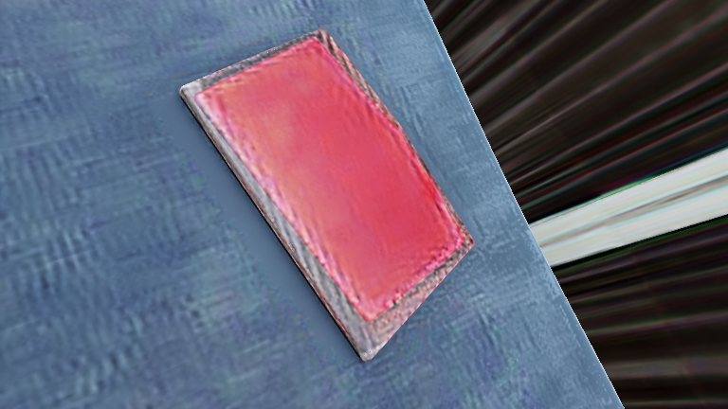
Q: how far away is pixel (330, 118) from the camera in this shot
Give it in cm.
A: 24.1
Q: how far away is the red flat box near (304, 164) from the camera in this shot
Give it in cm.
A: 22.7
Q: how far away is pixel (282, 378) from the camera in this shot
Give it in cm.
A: 20.0
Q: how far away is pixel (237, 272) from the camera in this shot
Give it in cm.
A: 20.5
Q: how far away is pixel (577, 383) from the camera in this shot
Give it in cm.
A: 27.0
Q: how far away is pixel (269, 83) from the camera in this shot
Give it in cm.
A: 23.1
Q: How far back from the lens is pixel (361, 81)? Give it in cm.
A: 25.7
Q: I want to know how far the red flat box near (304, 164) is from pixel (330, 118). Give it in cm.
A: 2.7
